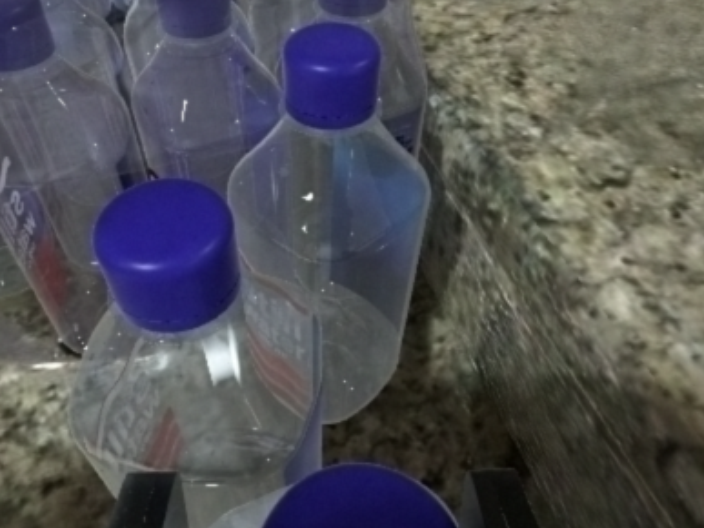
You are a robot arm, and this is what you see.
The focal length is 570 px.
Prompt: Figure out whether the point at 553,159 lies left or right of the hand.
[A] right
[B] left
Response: [A]

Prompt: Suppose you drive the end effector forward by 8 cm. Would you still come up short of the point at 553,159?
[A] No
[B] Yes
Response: [B]

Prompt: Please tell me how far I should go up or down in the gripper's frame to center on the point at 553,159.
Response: up: 1.7 cm

